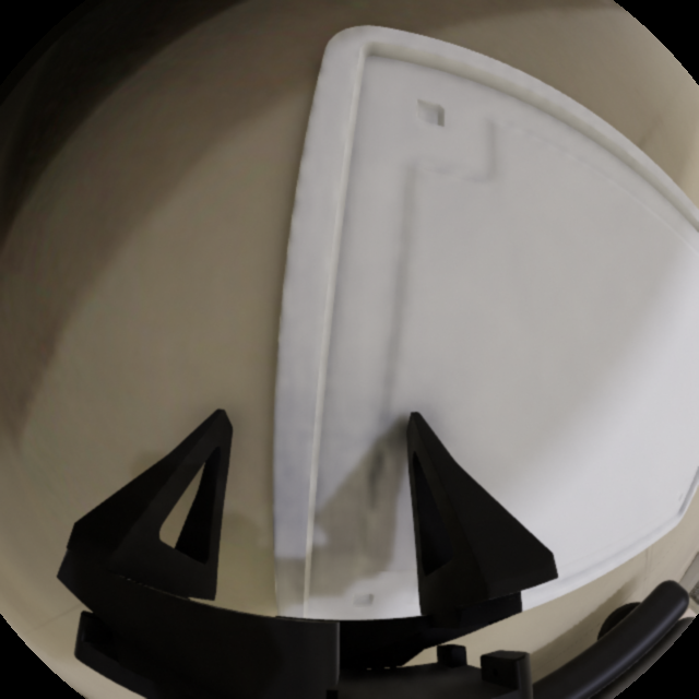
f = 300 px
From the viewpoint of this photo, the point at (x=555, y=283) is 12 centimetres away.
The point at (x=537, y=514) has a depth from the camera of 14 centimetres.
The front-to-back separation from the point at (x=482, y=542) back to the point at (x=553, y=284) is 6 centimetres.
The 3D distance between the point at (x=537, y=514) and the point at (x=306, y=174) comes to 21 centimetres.
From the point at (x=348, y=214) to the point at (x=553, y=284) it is 10 centimetres.
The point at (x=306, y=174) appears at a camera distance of 10 centimetres.
